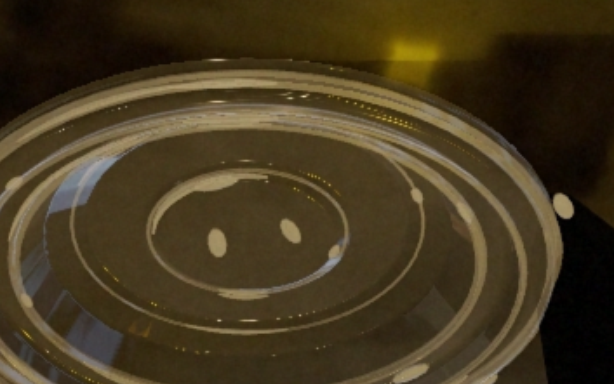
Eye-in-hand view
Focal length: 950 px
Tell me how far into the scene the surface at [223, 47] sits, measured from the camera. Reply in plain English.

12cm from the camera.

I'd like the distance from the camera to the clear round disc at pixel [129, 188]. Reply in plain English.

About 13cm from the camera.

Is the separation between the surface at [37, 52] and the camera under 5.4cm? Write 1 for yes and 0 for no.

0

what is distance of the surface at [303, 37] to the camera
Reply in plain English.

Roughly 12cm from the viewpoint.

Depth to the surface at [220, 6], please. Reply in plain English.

Roughly 12cm from the viewpoint.

